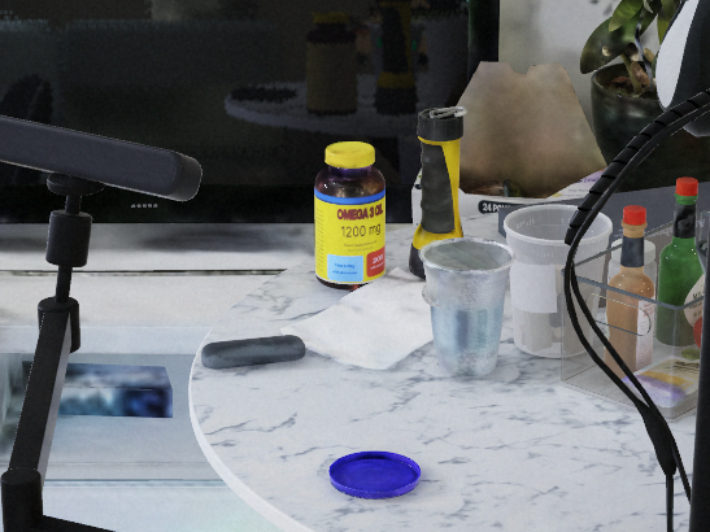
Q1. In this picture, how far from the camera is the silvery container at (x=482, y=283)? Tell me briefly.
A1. Somewhere near 2.22 metres.

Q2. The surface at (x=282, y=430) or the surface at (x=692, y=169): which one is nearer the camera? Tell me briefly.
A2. The surface at (x=282, y=430), it seems.

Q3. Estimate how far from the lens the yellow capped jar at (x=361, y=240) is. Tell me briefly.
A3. Approximately 2.47 metres.

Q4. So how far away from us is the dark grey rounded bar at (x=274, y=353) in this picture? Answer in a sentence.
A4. The camera is 2.30 metres from the dark grey rounded bar at (x=274, y=353).

